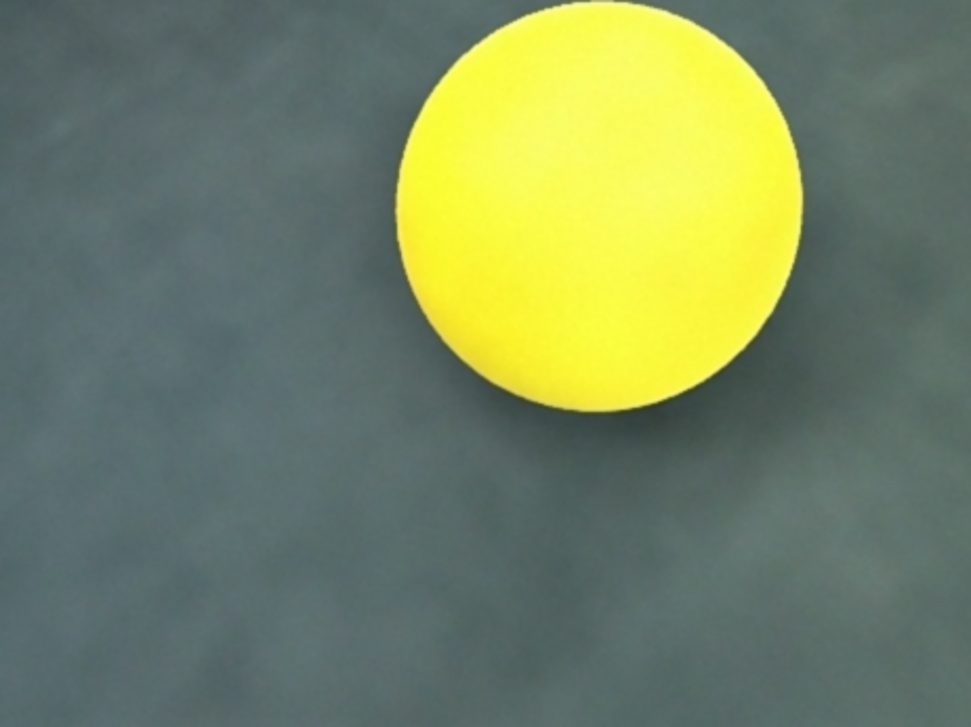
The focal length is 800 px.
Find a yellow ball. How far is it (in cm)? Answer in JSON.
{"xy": [616, 272], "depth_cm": 8.0}
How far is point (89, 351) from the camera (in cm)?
13.0
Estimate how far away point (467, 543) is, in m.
0.112
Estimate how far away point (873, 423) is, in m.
0.115
